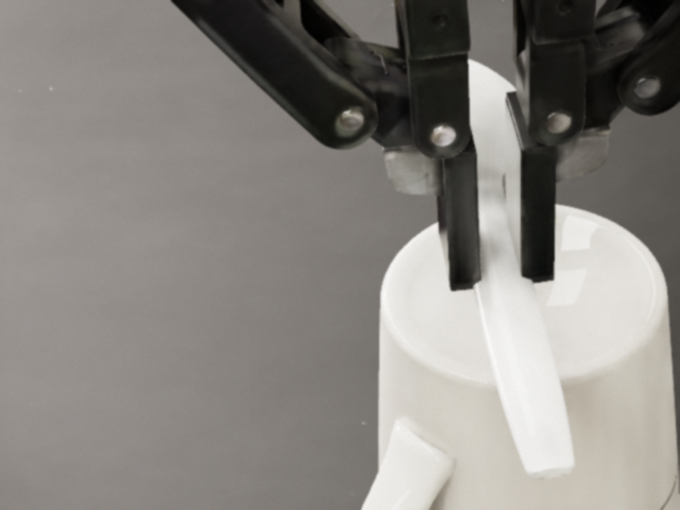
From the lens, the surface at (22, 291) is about 0.659 m away.
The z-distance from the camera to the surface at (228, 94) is 0.746 m.
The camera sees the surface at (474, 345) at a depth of 0.429 m.
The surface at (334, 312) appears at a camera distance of 0.636 m.
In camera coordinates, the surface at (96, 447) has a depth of 0.594 m.
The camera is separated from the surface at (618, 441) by 0.430 m.
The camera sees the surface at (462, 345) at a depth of 0.429 m.
